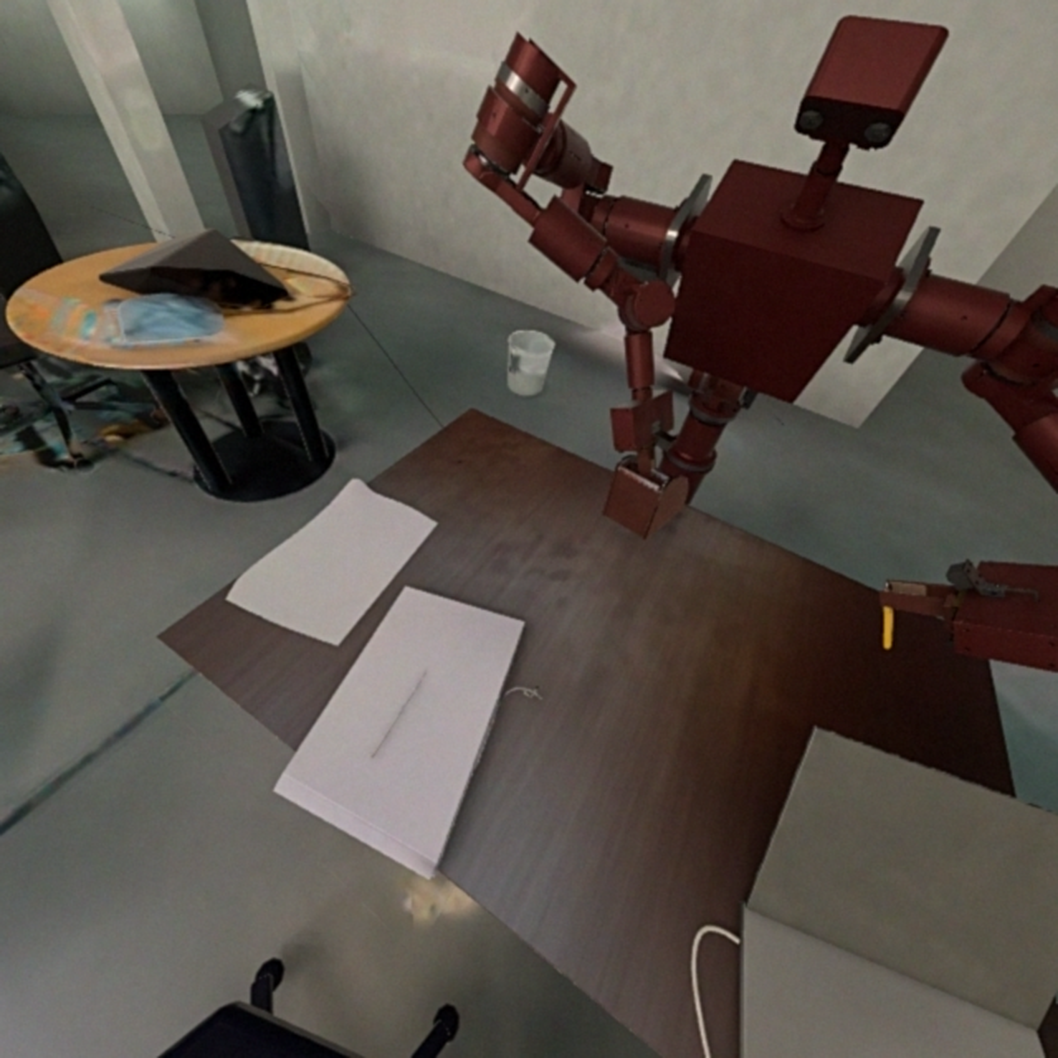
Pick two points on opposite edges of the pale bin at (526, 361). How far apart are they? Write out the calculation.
True span ≈ 37.4 cm
Opposite edges: (531, 330), (531, 395)
Span in pixels = 395 - 330 = 65 px
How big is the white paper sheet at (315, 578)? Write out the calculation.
True span ≈ 31.2 cm
Opposite edges: (278, 624), (383, 496)
Span in pixels = √((383 - 278)² + (624 - 496)²) = 166 px
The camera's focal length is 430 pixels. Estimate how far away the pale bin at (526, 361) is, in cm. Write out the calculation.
Distance = focal length × true span / span in pixels = 430 × 37.4 / 65 = 247.4 cm
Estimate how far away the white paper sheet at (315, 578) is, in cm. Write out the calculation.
Distance = focal length × true span / span in pixels = 430 × 31.2 / 166 = 80.8 cm
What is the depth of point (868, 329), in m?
0.676
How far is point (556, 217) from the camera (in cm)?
57.3
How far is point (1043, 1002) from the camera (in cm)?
45.6
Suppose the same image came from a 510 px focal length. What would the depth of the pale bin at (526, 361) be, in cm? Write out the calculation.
Distance = focal length × true span / span in pixels = 510 × 37.4 / 65 = 293.4 cm
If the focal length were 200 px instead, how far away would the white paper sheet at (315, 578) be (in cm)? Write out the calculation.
Distance = focal length × true span / span in pixels = 200 × 31.2 / 166 = 37.6 cm
